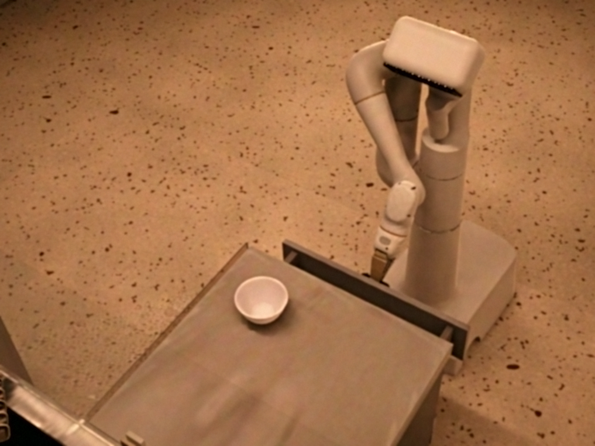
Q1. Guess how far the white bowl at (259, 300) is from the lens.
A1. 6.6 ft

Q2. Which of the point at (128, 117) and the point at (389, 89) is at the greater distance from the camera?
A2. The point at (128, 117)

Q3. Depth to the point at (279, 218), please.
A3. 10.9 ft

